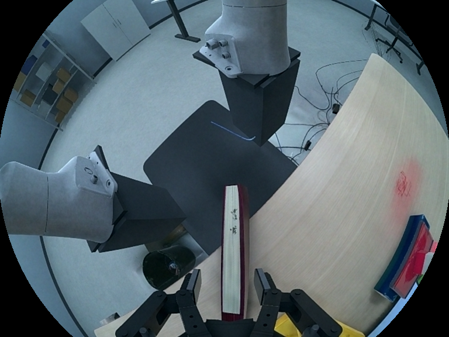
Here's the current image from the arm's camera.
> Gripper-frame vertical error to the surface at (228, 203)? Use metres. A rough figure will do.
0.07 up
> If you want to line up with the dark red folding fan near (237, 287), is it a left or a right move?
right
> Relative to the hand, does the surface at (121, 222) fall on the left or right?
left
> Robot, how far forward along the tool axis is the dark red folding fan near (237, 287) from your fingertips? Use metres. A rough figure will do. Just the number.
0.03
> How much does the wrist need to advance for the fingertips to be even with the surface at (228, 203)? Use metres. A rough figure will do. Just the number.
0.05
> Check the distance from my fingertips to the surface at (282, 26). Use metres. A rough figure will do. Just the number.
0.36
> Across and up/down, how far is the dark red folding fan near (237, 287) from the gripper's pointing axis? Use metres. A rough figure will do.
0.01 to the right, then 0.04 down
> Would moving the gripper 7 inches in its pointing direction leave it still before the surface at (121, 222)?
No.
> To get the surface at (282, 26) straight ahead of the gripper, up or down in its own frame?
up
